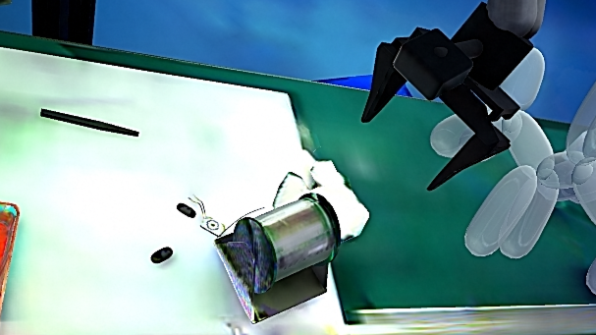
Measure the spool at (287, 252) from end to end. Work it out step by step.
Actual size ≈ 11.3 cm
Edge pixels: (230, 277), (340, 229)
Size in pixels = √((340 - 230)² + (277 - 229)²) = 120 px
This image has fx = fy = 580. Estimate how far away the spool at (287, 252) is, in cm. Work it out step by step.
Distance = focal length × actual size / size in pixels = 580 × 11.3 / 120 = 54.6 cm
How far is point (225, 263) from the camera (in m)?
0.550
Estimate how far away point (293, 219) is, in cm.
51.4
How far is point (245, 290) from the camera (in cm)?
52.7
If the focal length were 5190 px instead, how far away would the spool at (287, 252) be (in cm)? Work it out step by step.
Distance = focal length × actual size / size in pixels = 5190 × 11.3 / 120 = 488.7 cm
